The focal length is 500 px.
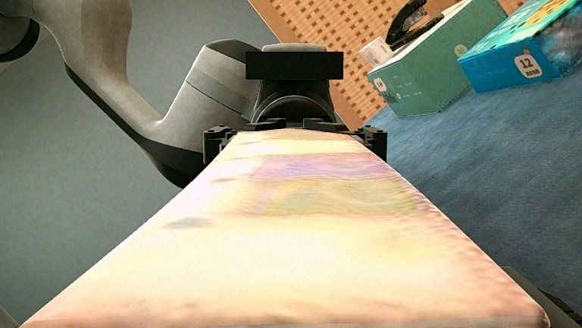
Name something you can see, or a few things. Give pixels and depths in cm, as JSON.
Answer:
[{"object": "small box", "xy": [380, 53], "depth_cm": 80.6}, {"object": "black stapler", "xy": [405, 14], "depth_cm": 78.5}]

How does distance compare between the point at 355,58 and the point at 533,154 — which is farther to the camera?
the point at 355,58

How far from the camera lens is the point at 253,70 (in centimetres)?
46.2

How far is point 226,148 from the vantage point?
0.286 meters

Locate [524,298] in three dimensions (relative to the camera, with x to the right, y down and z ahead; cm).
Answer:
(4.0, 2.3, 8.6)

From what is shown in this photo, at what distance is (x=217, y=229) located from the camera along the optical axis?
0.122 m

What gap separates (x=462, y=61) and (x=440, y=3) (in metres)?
0.492

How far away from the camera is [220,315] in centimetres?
7.8

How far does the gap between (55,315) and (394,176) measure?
0.454ft

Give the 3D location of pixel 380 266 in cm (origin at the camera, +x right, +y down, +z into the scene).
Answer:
(1.8, 2.1, 10.2)

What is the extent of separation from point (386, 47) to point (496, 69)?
0.245 m

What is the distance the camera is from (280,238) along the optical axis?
119mm

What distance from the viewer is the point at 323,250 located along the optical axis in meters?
0.109

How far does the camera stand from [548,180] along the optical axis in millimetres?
359

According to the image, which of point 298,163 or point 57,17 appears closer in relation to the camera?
point 298,163

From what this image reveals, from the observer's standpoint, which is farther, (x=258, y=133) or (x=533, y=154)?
(x=533, y=154)

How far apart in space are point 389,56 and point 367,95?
30.1 centimetres

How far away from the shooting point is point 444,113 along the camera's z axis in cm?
70.2
